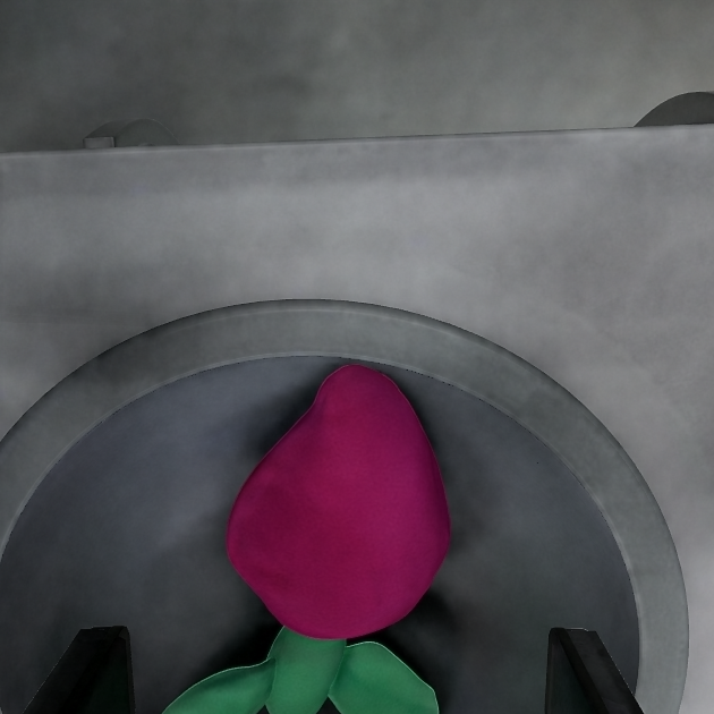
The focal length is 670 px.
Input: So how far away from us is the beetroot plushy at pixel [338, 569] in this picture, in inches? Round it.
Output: 6 inches
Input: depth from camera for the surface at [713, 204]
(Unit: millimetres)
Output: 126 millimetres
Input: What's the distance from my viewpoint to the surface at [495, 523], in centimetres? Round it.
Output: 19 centimetres
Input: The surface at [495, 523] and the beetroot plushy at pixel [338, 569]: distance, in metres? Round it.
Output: 0.05 metres
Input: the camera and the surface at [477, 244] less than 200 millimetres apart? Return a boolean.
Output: true
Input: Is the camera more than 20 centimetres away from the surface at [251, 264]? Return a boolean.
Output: false
